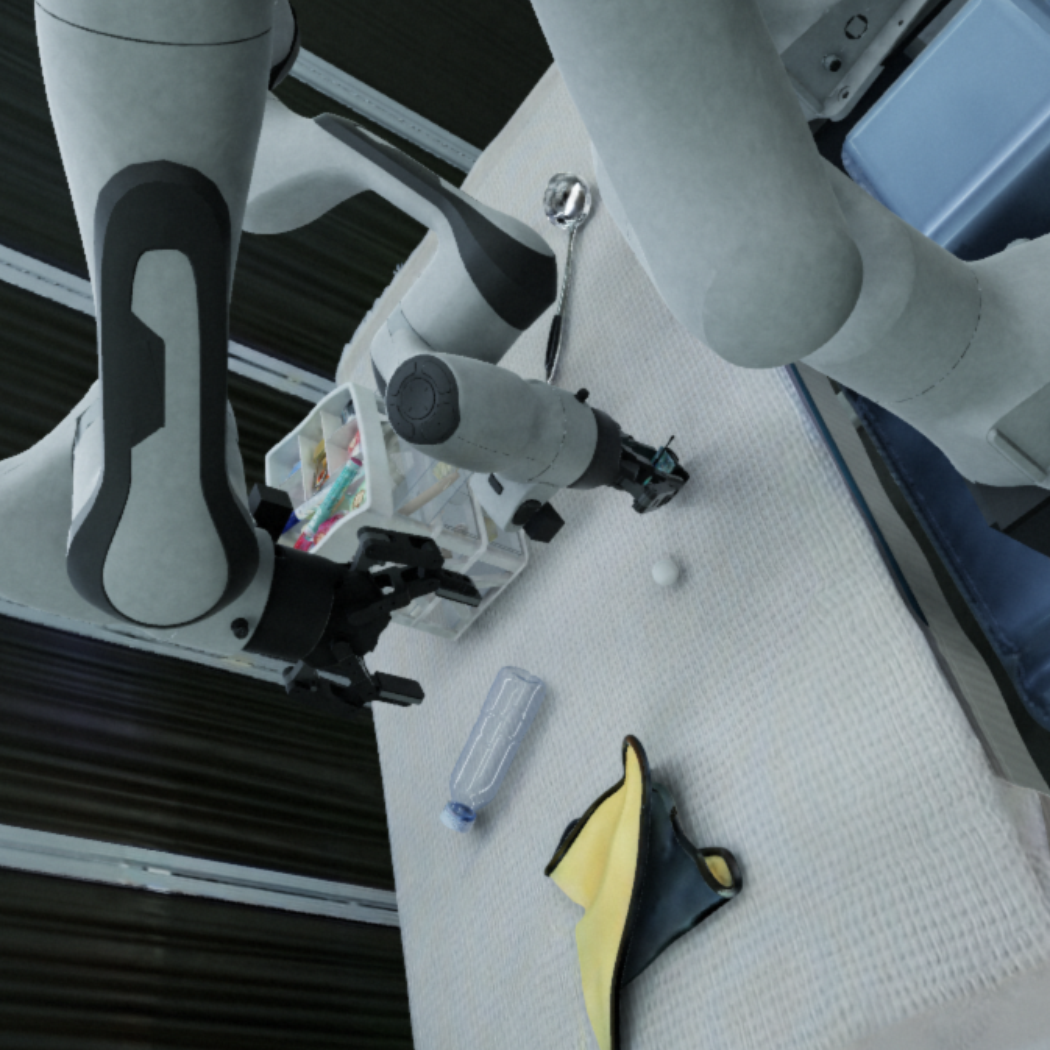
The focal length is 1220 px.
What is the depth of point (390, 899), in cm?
193.0
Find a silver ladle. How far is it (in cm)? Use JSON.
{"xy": [565, 188], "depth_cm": 153.8}
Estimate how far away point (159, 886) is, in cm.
170.1
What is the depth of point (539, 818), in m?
1.230
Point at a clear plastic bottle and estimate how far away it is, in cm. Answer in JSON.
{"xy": [504, 712], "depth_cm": 125.5}
